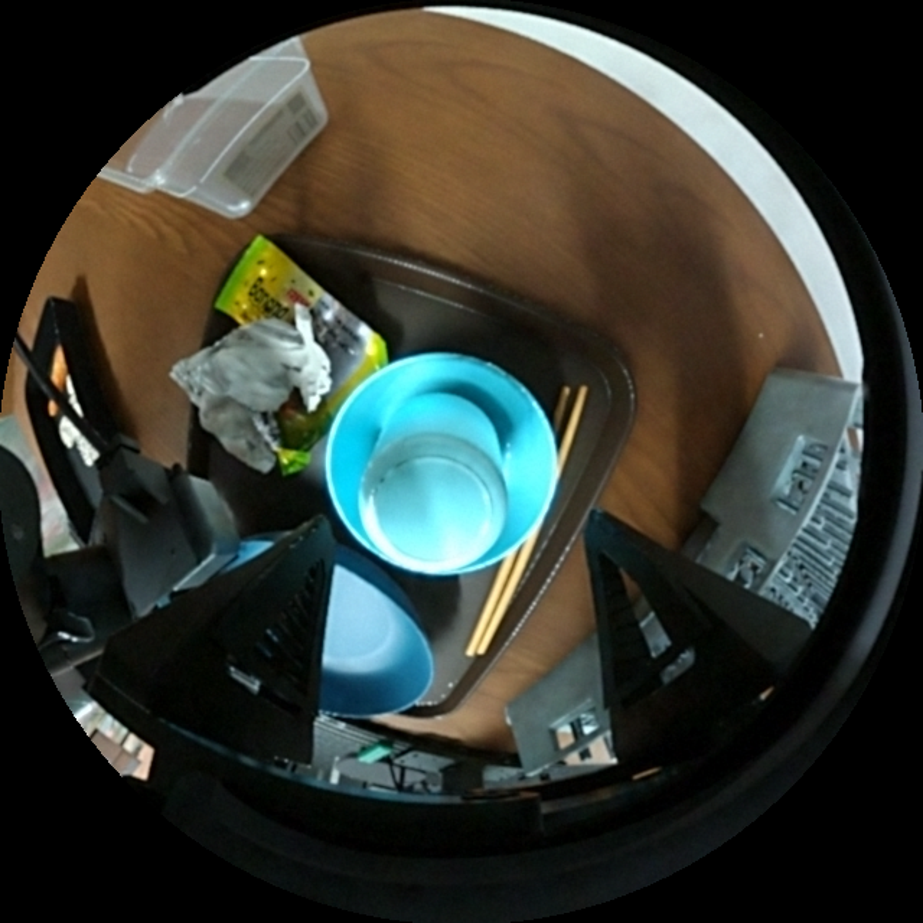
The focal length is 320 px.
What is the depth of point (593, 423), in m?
0.201
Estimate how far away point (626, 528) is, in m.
0.077
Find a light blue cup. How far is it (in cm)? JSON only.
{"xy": [433, 488], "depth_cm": 11.6}
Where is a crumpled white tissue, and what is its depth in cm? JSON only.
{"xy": [289, 351], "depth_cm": 14.6}
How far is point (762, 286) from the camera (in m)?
0.170
